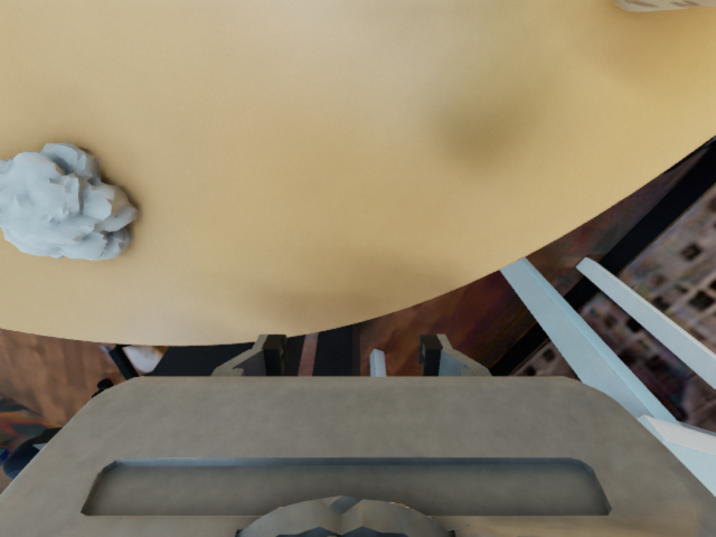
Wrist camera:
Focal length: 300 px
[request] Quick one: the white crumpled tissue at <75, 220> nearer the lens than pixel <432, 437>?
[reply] No.
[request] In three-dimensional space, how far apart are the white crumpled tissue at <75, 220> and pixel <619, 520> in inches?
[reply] 11.0
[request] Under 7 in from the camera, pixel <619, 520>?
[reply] Yes.
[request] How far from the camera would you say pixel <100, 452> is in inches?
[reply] 3.7
